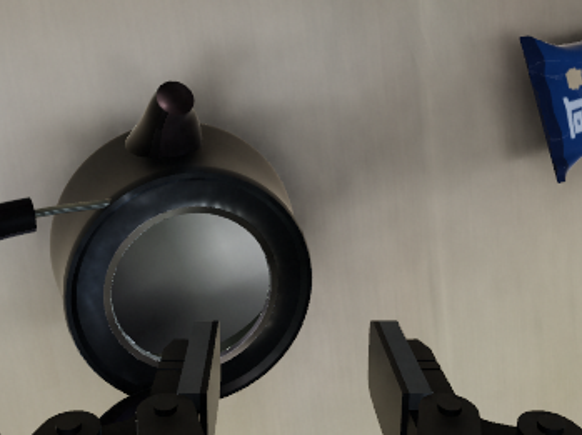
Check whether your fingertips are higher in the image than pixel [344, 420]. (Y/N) Y.
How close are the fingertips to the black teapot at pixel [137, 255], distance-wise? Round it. My estimate: 9 cm.
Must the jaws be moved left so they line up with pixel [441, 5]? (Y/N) N
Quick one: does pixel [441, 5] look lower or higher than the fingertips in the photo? In the photo, pixel [441, 5] appears higher than the fingertips.
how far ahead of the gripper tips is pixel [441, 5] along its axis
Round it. About 12 cm.
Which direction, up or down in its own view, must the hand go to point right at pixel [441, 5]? It has to go up to point at pixel [441, 5].
